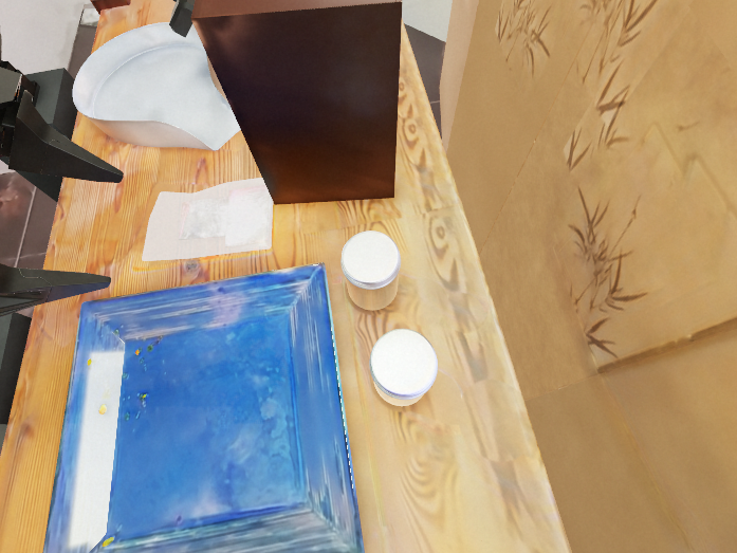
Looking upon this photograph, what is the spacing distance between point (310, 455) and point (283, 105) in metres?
0.37

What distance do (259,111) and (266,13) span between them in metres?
0.12

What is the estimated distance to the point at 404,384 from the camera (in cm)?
40.4

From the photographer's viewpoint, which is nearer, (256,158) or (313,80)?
(313,80)

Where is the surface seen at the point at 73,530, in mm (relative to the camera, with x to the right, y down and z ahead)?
(-300, 253, 437)

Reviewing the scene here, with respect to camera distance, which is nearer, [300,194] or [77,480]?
[77,480]

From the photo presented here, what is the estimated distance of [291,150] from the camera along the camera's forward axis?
1.581 feet

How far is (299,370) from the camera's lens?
0.50 meters

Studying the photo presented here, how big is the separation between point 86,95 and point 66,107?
0.287 feet

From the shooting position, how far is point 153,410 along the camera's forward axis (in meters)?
0.49

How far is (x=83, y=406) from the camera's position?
18.81 inches

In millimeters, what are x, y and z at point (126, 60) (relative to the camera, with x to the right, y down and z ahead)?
(-454, -402, 715)

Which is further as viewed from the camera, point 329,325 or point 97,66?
point 97,66

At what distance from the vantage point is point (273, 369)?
50.0cm

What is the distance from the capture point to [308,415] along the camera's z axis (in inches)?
18.77

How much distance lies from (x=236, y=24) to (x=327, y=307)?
0.31m

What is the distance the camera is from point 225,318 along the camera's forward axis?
0.52 meters
